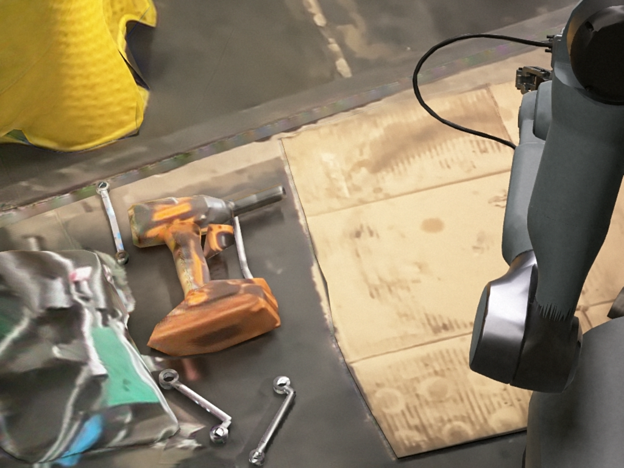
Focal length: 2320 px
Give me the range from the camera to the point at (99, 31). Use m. 3.42
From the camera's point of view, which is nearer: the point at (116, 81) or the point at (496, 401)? point at (496, 401)
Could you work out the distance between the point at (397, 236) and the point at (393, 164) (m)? 0.13
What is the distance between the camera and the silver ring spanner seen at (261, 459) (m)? 2.94
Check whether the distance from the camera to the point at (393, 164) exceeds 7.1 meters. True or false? False.
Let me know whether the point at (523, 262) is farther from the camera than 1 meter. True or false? True.
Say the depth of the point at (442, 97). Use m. 3.34
